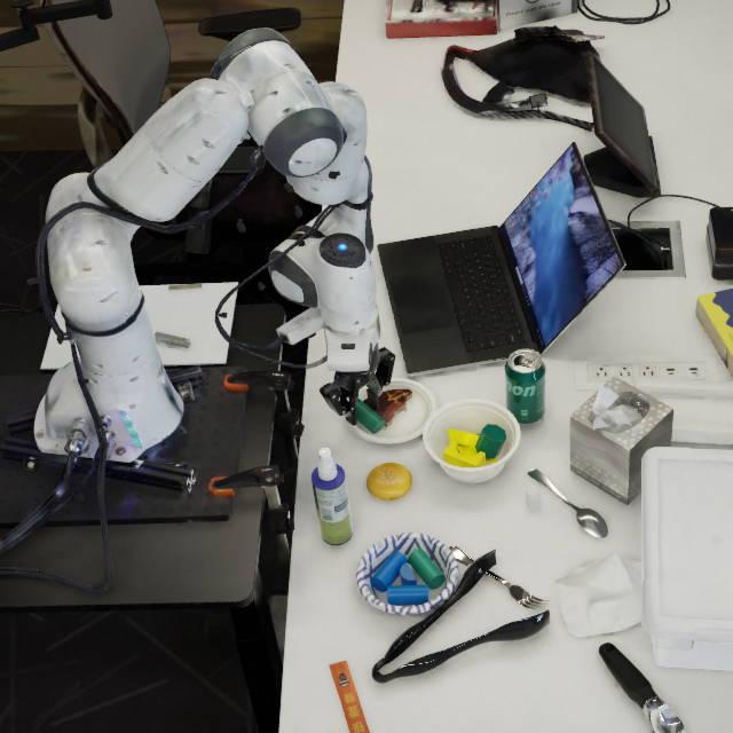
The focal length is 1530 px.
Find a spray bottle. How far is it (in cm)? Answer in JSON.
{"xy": [337, 495], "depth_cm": 227.1}
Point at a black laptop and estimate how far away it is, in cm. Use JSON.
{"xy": [439, 305], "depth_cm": 269.7}
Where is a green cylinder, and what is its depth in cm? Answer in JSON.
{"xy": [363, 409], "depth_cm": 249.8}
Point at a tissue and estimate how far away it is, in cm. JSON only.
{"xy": [611, 396], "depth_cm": 231.6}
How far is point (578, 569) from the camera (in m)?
2.26
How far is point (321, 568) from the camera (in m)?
2.32
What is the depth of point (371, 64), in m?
3.27
